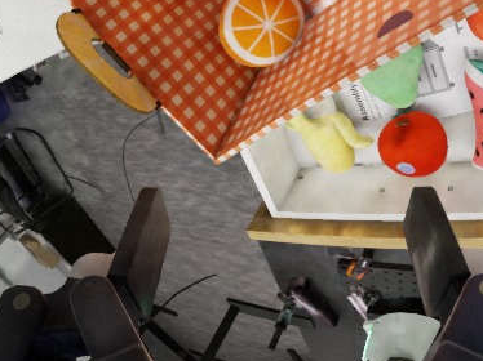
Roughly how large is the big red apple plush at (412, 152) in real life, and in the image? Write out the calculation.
Physical span ≈ 7.6 cm
Edges: (412, 112), (412, 177)
Span in pixels = 177 − 112 = 65 px
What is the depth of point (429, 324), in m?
0.571
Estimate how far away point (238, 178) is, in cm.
183.0
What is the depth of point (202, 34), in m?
0.251
